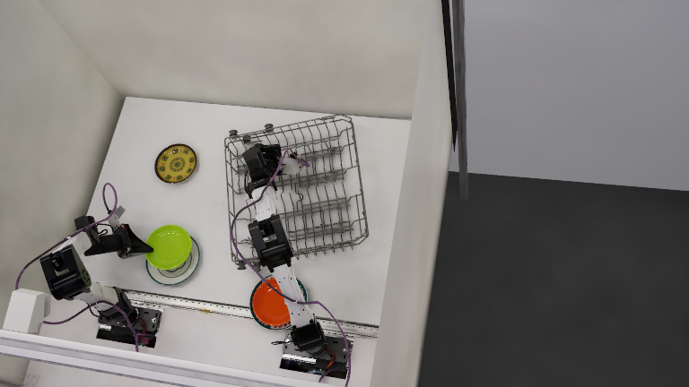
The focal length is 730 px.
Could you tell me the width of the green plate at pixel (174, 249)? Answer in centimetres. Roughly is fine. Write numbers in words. thirteen centimetres
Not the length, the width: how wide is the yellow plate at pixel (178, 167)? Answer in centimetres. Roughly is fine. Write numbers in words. fifteen centimetres
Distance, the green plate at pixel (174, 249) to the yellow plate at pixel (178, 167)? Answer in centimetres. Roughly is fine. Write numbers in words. thirty-one centimetres
